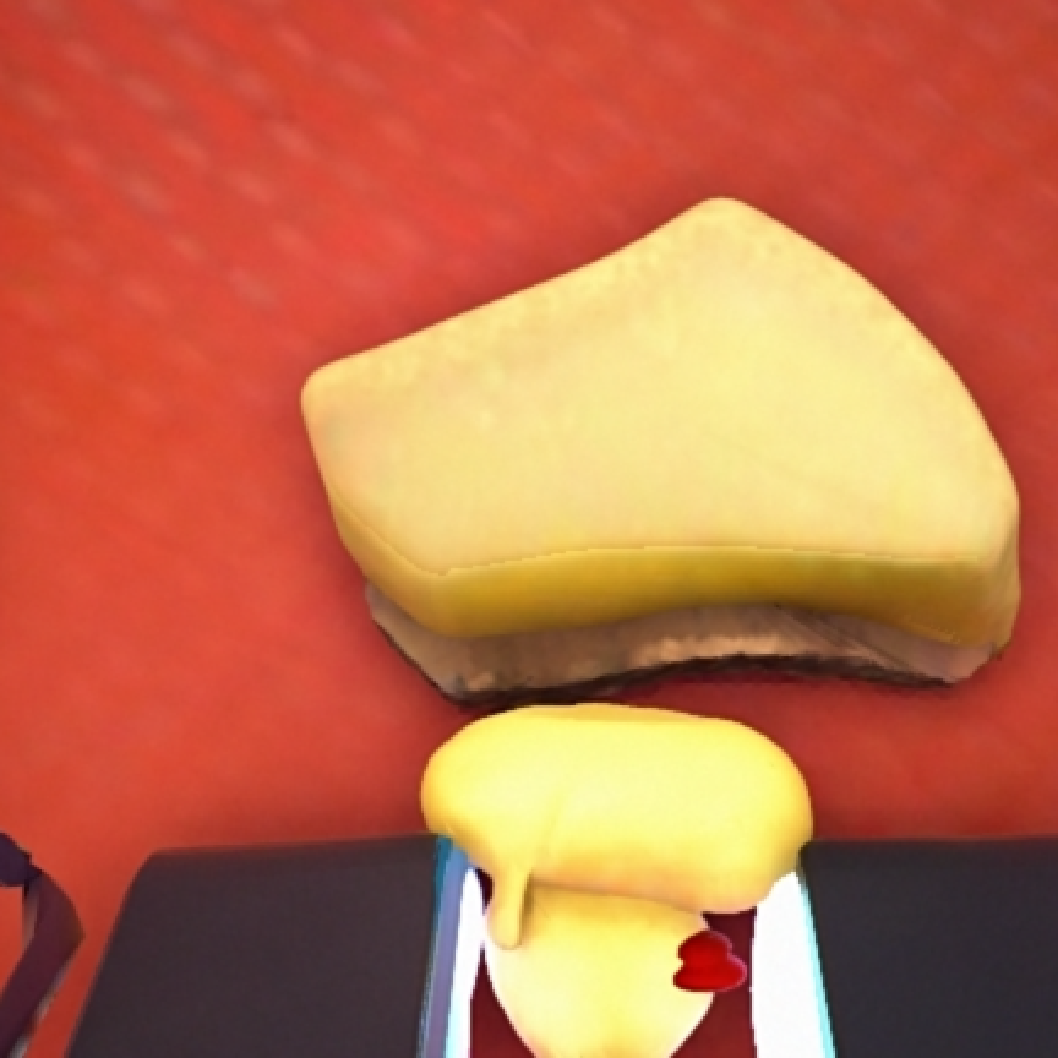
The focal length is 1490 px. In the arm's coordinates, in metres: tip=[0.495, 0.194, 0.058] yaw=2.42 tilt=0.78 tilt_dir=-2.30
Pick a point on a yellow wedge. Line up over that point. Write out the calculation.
Yellow wedge: pixel (767, 451)
Going straight down, the gripper lands at: (612, 855)
Gap right in the image ~ 0.014 m
Gap up in the image ~ 0.036 m
Image right, in the arm's axes = (cos(yaw), sin(yaw)) = (cos(2.42), sin(2.42)) = (-0.751, 0.661)
Image up, in the arm's axes = (-sin(yaw), cos(yaw)) = (-0.661, -0.751)
Move = gap right * image right + gap up * image up = 0.014 * (-0.751, 0.661) + 0.036 * (-0.661, -0.751) = (-0.034, -0.018) m
Target = tip + move = (0.495, 0.194) + (-0.034, -0.018) = (0.461, 0.176) m
Distance to move = sqrt((-0.034)**2 + (-0.018)**2) = 0.038 m
Lined up to begin with (within 0.02 m)? 0.038 >= 0.02, so no
